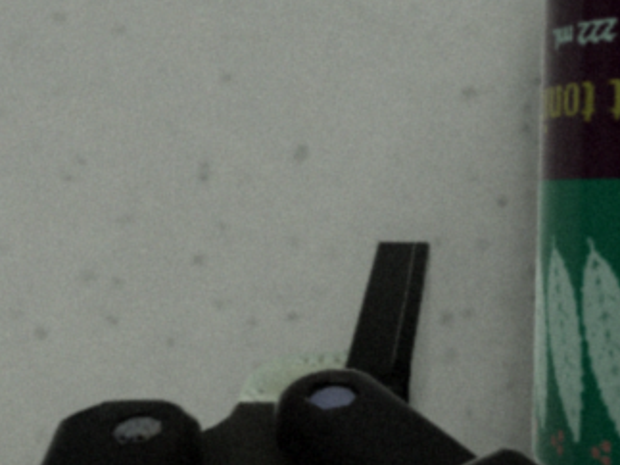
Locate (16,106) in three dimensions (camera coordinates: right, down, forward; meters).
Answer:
(-0.060, -0.026, 0.245)

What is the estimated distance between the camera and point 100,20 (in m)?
0.242

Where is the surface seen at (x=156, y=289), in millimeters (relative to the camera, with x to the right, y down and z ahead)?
(-31, 11, 240)

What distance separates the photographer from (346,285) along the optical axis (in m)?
0.234

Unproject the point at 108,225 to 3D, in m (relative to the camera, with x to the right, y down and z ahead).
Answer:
(-0.041, -0.002, 0.242)

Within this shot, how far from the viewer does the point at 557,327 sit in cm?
18.5

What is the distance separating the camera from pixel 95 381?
0.796 ft

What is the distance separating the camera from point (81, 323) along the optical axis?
0.243 m

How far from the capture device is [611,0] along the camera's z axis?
175 mm

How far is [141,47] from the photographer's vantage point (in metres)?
0.240

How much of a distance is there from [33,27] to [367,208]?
0.079 m

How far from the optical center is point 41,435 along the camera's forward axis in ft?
0.803

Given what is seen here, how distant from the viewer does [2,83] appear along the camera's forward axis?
0.245m
